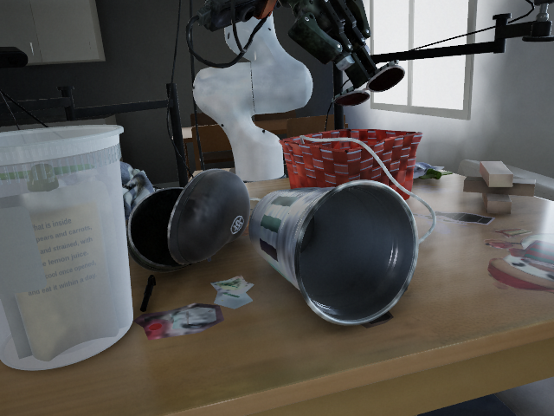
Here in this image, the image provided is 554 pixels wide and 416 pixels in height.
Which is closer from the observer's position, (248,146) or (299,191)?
(299,191)

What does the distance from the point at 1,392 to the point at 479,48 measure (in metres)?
1.110

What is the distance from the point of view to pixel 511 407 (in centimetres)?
99.7

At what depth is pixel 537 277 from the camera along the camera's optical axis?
0.336 meters

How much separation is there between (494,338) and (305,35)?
35.4 cm

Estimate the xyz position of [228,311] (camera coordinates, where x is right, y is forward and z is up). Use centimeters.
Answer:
(-3.6, 31.8, -7.7)

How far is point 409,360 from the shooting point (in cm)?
25.6

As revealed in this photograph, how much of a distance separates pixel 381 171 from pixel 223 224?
0.722ft

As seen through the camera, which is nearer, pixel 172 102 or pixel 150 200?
pixel 150 200

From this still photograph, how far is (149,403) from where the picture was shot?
0.230 metres

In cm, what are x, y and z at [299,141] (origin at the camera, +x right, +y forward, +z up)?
(3.0, 58.6, 9.0)

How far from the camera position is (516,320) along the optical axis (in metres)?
0.282

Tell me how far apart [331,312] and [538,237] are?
0.249 m

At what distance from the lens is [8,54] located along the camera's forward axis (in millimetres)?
779

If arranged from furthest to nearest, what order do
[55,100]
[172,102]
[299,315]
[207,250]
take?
[172,102] → [55,100] → [207,250] → [299,315]

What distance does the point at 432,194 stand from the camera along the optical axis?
0.581 metres

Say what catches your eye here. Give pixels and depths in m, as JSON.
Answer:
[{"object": "wooden plank", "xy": [473, 186], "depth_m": 0.519}, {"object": "silver tumbler", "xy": [356, 243], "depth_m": 0.352}, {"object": "black oval container", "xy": [222, 215], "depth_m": 0.379}, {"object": "wooden block", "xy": [491, 173], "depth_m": 0.483}, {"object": "white cable", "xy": [331, 139], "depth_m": 0.467}]

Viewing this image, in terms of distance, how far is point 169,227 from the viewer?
0.344m
